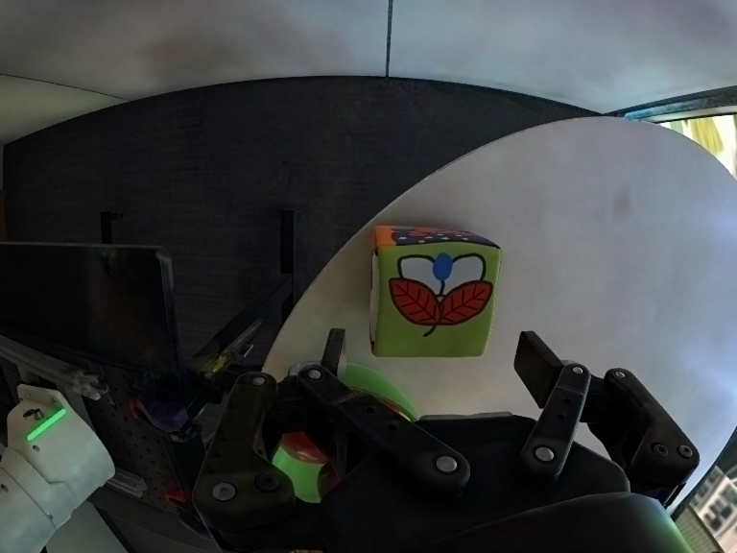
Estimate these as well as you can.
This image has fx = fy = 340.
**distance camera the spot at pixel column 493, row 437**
about 8.4 cm

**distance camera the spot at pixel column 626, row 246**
about 26.9 cm

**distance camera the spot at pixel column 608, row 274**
about 27.7 cm

